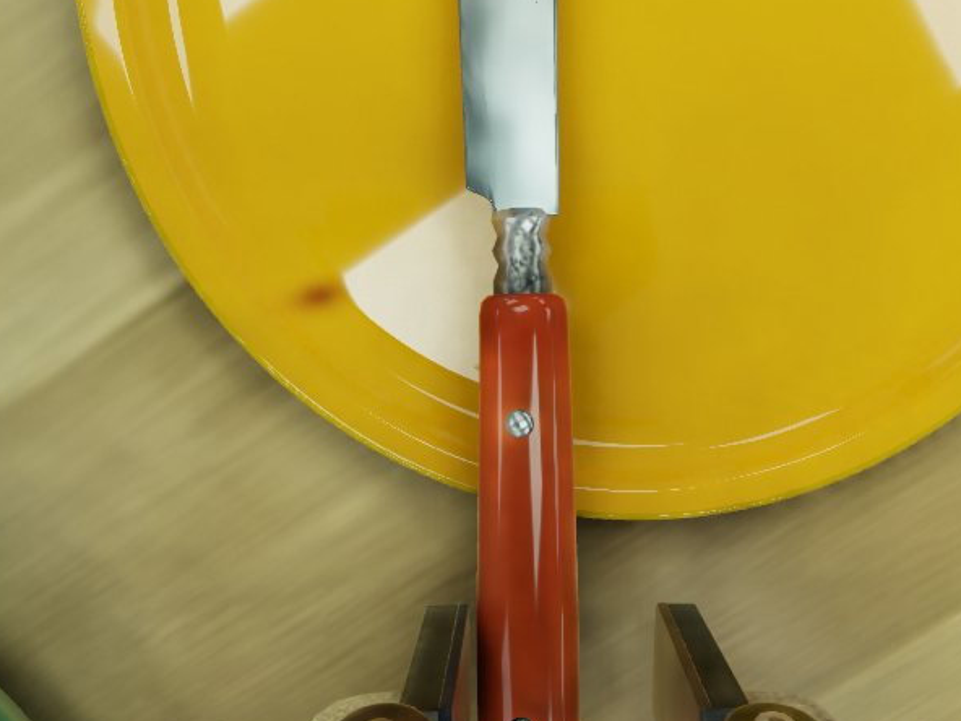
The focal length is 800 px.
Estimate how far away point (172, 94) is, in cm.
13.0
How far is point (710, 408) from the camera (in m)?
0.145
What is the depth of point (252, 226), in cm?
13.6
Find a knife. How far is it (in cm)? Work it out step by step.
Pixel: (526, 64)
Opposite edges: (478, 389), (571, 386)
Size in pixels = √((571 - 478)² + (389 - 386)²) = 93 px
True size ≈ 1.5 cm
Depth = focal length × true size / size in pixels = 800 × 1.5 / 93 = 12.9 cm
